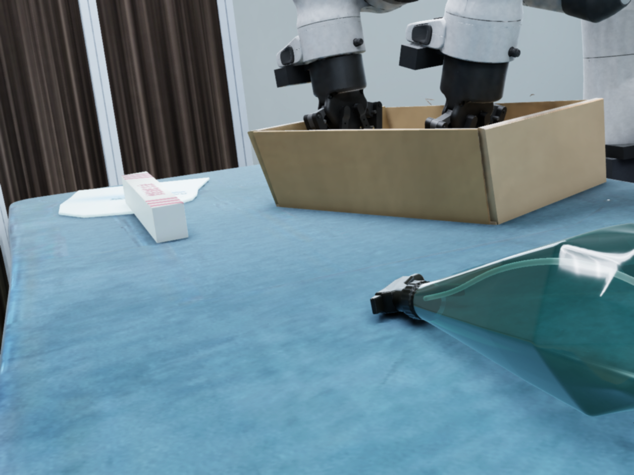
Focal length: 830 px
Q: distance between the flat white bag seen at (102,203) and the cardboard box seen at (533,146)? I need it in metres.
0.726 meters
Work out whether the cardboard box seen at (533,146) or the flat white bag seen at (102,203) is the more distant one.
The flat white bag
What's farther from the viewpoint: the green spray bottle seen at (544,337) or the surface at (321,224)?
The surface at (321,224)
